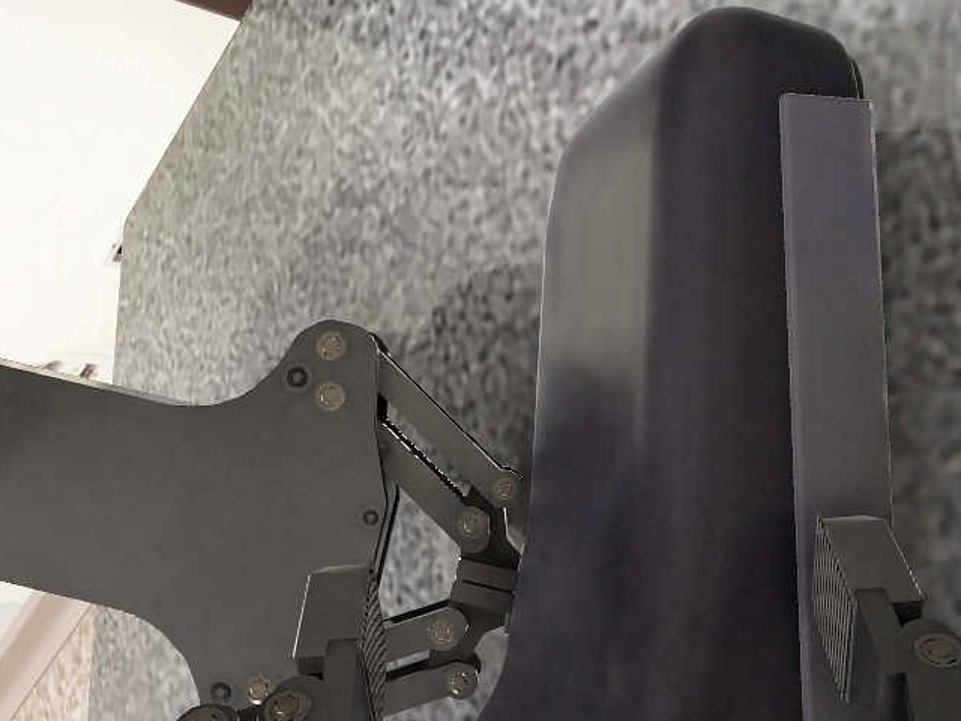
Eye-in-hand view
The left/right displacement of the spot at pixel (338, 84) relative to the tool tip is 5 cm to the left.
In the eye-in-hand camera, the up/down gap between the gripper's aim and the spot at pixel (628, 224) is 3 cm up.
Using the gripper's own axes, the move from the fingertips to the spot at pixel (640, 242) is 1 cm to the right, 3 cm up and 4 cm forward.
